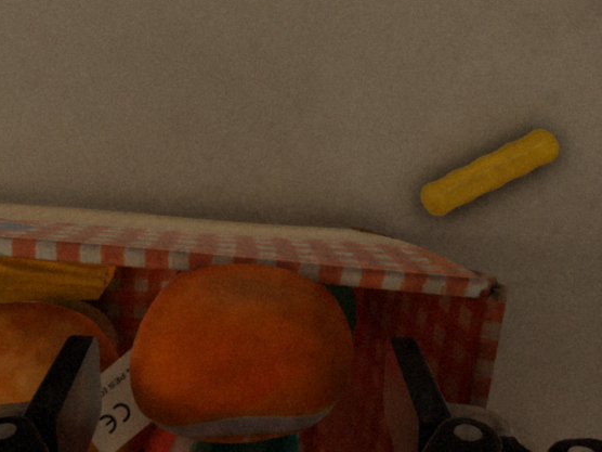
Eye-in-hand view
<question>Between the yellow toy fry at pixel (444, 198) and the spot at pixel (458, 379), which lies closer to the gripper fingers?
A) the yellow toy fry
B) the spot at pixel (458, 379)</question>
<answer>B</answer>
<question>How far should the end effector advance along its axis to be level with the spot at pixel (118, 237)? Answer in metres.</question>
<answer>0.012 meters</answer>
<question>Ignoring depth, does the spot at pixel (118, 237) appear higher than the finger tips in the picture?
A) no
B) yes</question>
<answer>B</answer>
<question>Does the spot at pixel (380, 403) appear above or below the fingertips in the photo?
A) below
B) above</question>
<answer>A</answer>
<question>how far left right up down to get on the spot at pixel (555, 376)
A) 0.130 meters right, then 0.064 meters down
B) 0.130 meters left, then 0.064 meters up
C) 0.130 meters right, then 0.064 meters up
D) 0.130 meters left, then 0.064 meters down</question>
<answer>A</answer>
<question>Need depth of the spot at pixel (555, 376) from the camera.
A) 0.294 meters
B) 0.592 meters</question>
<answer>A</answer>
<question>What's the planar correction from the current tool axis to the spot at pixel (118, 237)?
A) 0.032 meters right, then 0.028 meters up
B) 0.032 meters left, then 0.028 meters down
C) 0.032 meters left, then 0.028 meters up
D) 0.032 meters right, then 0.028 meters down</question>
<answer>C</answer>
